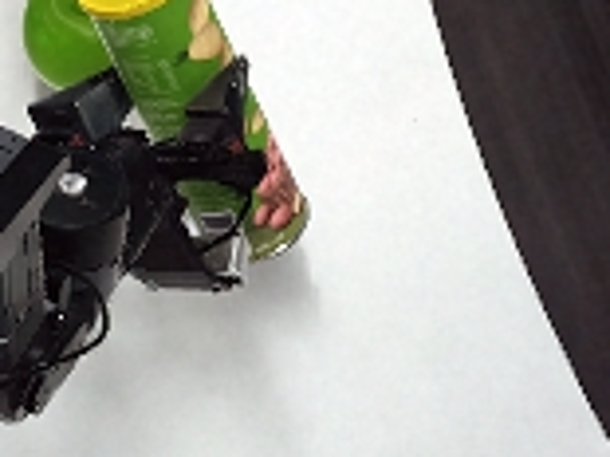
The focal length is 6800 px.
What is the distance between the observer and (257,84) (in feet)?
13.601

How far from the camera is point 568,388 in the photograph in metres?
4.024

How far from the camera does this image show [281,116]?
4132 mm

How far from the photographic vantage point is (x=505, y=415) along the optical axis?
4009mm

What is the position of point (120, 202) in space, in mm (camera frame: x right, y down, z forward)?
(-103, -14, 3778)

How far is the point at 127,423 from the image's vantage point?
13.097ft

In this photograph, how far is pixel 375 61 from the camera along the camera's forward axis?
4161 millimetres

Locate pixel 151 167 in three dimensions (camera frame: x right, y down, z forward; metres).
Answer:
(-0.087, -0.035, 3.873)

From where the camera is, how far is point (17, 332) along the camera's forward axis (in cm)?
374.3

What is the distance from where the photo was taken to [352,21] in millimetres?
4178

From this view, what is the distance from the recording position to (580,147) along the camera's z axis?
4962 millimetres
